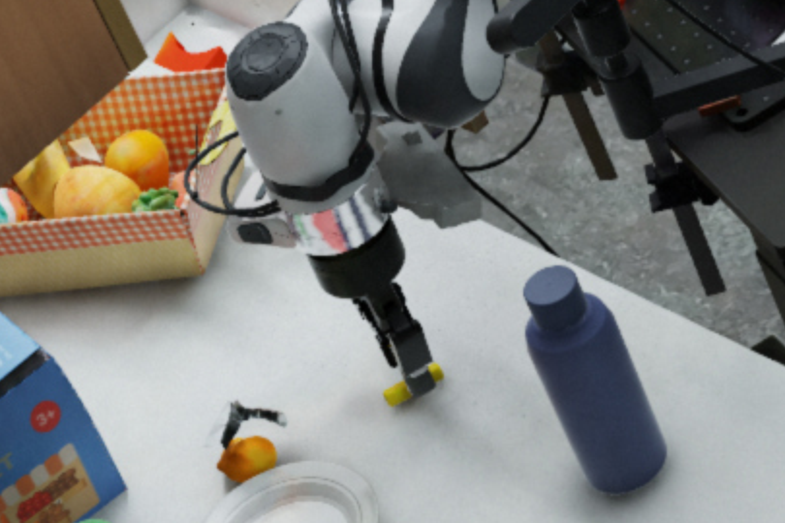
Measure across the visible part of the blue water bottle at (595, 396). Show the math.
True span: about 6.9 cm
Edge pixels: (556, 414), (639, 378)
Span in the image = sqrt((639 - 556)^2 + (414 - 378)^2) = 90 px
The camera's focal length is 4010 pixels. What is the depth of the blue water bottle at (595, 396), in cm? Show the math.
Depth = focal length * true span / span in the image = 4010 * 6.9 / 90 = 307.4 cm
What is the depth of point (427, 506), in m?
3.190
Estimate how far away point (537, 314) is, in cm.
301.2
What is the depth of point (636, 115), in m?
3.065
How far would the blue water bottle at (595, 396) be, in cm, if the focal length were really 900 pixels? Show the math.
Depth = focal length * true span / span in the image = 900 * 6.9 / 90 = 69.0 cm
